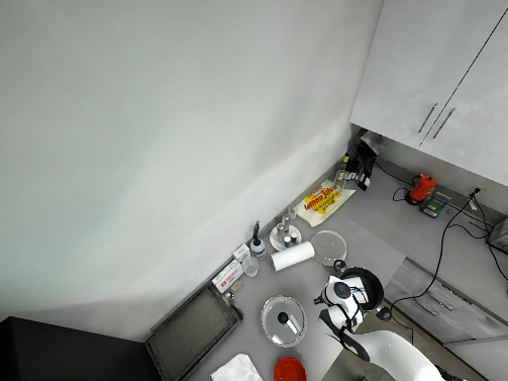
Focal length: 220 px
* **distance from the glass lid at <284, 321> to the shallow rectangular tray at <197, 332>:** 0.50 m
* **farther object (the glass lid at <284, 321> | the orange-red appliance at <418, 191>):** the orange-red appliance
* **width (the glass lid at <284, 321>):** 0.25 m
